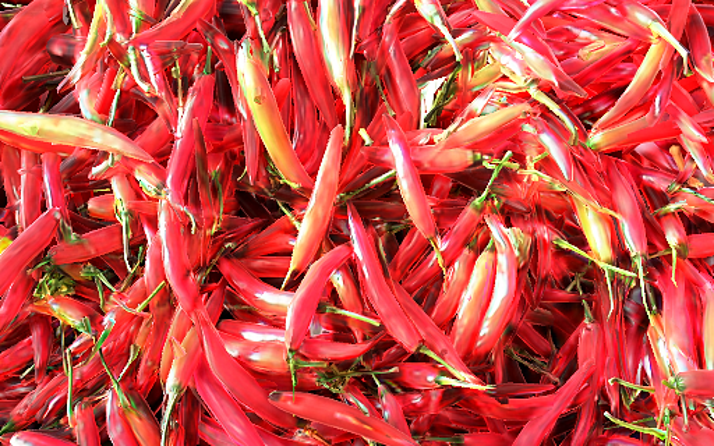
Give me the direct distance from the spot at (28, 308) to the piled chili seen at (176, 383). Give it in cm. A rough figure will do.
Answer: 14
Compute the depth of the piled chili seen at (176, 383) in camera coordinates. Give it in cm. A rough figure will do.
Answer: 46
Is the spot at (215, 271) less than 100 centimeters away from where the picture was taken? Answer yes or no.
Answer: yes
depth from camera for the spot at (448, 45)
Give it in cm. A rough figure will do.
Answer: 51
